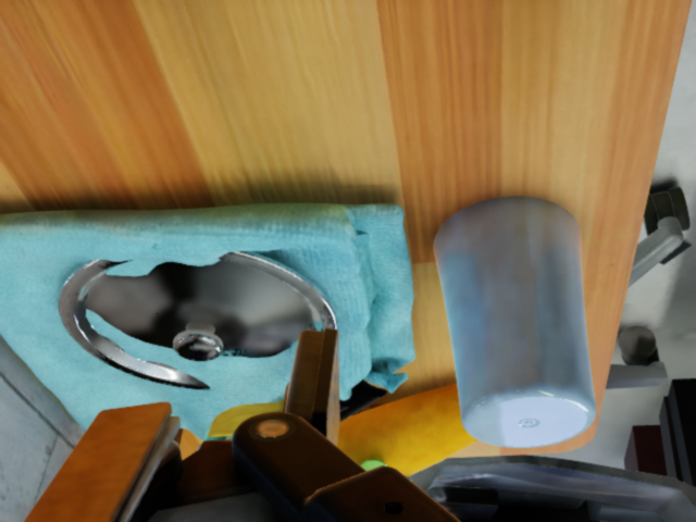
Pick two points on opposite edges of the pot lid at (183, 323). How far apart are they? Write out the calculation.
Physical size ≈ 9.9 cm
Opposite edges: (66, 330), (335, 314)
Apparent size = √((335 − 66)² + (330 − 314)²) = 269 px
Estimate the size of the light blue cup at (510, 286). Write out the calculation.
Physical size ≈ 7.7 cm
Opposite edges: (502, 196), (527, 447)
Apparent size = √((527 − 502)² + (447 − 196)²) = 252 px
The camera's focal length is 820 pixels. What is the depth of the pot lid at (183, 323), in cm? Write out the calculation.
Distance from the camera = focal length × physical size / apparent size = 820 × 9.9 / 269 = 30.2 cm
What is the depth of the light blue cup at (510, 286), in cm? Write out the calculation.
Distance from the camera = focal length × physical size / apparent size = 820 × 7.7 / 252 = 25.1 cm
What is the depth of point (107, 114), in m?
0.235
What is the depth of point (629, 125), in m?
0.235
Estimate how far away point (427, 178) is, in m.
0.255
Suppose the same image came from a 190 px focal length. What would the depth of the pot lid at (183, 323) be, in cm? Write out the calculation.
Distance from the camera = focal length × physical size / apparent size = 190 × 9.9 / 269 = 7.0 cm
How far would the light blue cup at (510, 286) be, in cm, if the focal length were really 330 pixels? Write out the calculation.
Distance from the camera = focal length × physical size / apparent size = 330 × 7.7 / 252 = 10.1 cm
